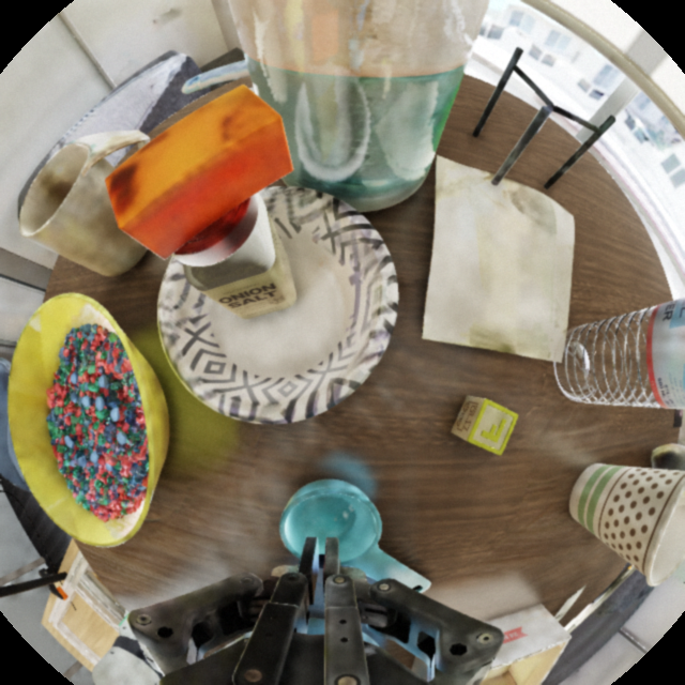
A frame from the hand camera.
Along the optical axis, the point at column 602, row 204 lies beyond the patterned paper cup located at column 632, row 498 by 10 centimeters.
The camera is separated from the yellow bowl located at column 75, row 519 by 13 centimeters.
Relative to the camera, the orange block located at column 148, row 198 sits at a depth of 7 centimeters.
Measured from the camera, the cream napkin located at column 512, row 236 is 19 centimeters away.
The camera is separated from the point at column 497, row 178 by 18 centimeters.
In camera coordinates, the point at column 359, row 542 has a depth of 17 centimeters.
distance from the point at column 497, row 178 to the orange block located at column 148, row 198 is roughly 22 centimeters
